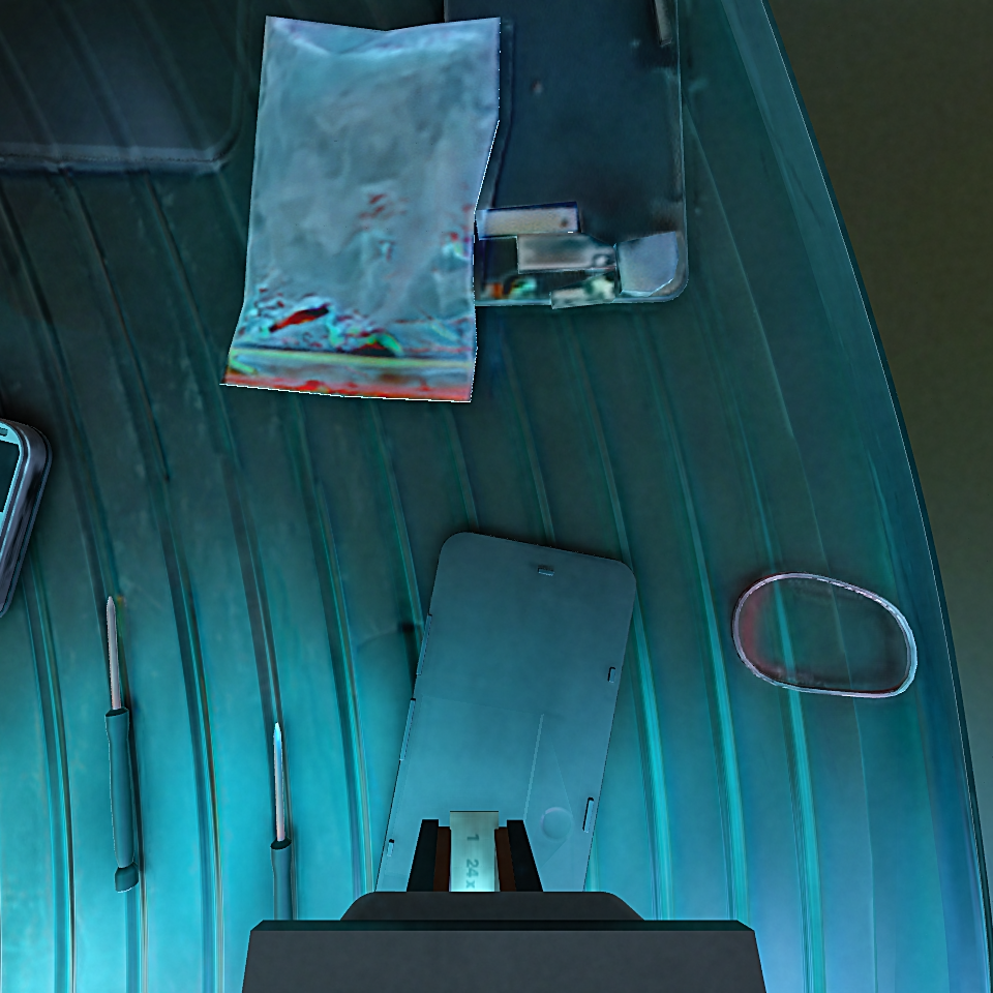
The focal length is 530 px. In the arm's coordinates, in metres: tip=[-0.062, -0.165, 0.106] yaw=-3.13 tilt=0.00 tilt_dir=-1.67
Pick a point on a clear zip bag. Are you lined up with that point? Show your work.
Clear zip bag: at (324, 217)
Where the gripper would land: (470, 793)
Offset right in the image ≈ -0.041 m
Offset up in the image ≈ 0.161 m
Image right, in the arm's axes = (cos(yaw), sin(yaw)) = (cos(-3.13), sin(-3.13)) = (-1.000, -0.012)
Image up, in the arm's axes = (-sin(yaw), cos(yaw)) = (0.012, -1.000)
Move = offset right × image right + offset up × image up = -0.041 × (-1.000, -0.012) + 0.161 × (0.012, -1.000) = (0.043, -0.161) m
Target = tip + move = (-0.062, -0.165) + (0.043, -0.161) = (-0.019, -0.326) m
Distance to move = √(0.043² + (-0.161)²) = 0.167 m
Lined up (within 0.02 m)? 0.167 ≥ 0.02, so no
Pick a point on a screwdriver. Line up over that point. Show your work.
Screwdriver: at (281, 876)
Where the gripper would land: (470, 793)
Offset right in the image ≈ -0.051 m
Offset up in the image ≈ -0.020 m
Image right, in the arm's axes = (cos(yaw), sin(yaw)) = (cos(-3.13), sin(-3.13)) = (-1.000, -0.012)
Image up, in the arm's axes = (-sin(yaw), cos(yaw)) = (0.012, -1.000)
Move = offset right × image right + offset up × image up = -0.051 × (-1.000, -0.012) + (-0.020) × (0.012, -1.000) = (0.051, 0.021) m
Target = tip + move = (-0.062, -0.165) + (0.051, 0.021) = (-0.011, -0.144) m
Distance to move = √(0.051² + 0.021²) = 0.055 m
Lined up to begin with (within 0.02 m)? 0.055 ≥ 0.02, so no
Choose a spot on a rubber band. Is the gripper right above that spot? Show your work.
Rubber band: at (734, 628)
Where the gripper would land: (470, 793)
Offset right in the image ≈ 0.075 m
Offset up in the image ≈ 0.045 m
Image right, in the arm's axes = (cos(yaw), sin(yaw)) = (cos(-3.13), sin(-3.13)) = (-1.000, -0.012)
Image up, in the arm's axes = (-sin(yaw), cos(yaw)) = (0.012, -1.000)
Move = offset right × image right + offset up × image up = 0.075 × (-1.000, -0.012) + 0.045 × (0.012, -1.000) = (-0.074, -0.046) m
Target = tip + move = (-0.062, -0.165) + (-0.074, -0.046) = (-0.136, -0.211) m
Distance to move = √((-0.074)² + (-0.046)²) = 0.087 m
Lined up (within 0.02 m)? 0.087 ≥ 0.02, so no
